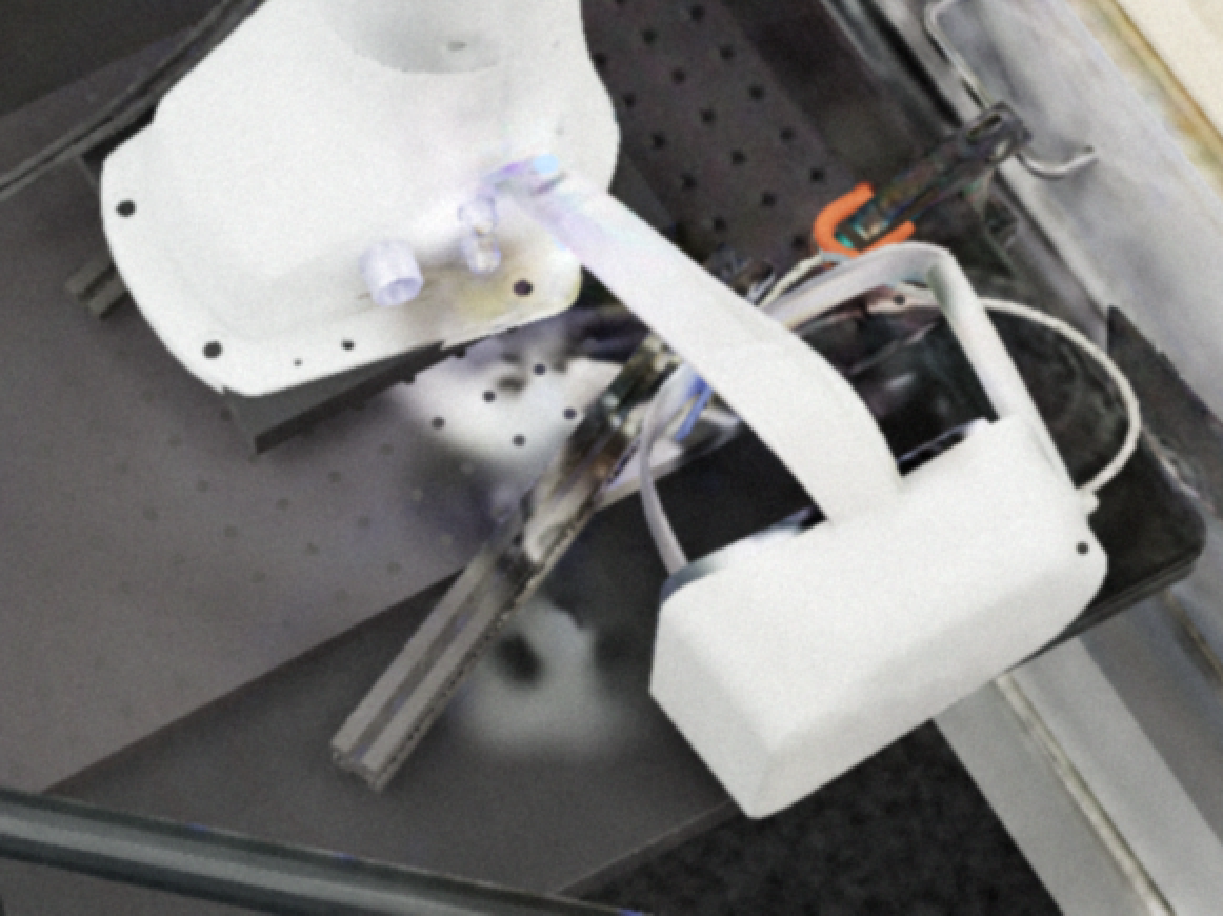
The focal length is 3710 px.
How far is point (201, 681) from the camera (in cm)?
151.5
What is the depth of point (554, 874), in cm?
148.1
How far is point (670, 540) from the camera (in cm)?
148.0
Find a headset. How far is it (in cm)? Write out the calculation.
Location: (800, 626)
Endpoints: (642, 494), (992, 324)
Apparent size = sqrt((992 - 642)**2 + (494 - 324)**2) = 389 px
Physical size ~ 16.2 cm
Depth = focal length * physical size / apparent size = 3710 * 16.2 / 389 = 154.5 cm
